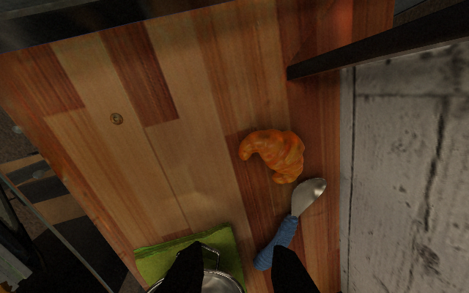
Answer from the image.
The orange toy croissant lies ahead of the gripper tips, along the gripper axis, by 1.8 in.
Taken left-right from the claw, the orange toy croissant is located 1.0 in right.
The fingertips will meet the spot at pixel column 113, row 89 after a gripper-frame move of 3.4 in left, 3.6 in up and 2.0 in forward.
Along the gripper's pointing direction, the spot at pixel column 250, row 94 lies ahead of the fingertips by 2.6 in.
Measured from the fingertips, the spot at pixel column 17, row 124 is 6.7 in away.
The lateral correction needed for the spot at pixel column 250, row 94 is to the right.
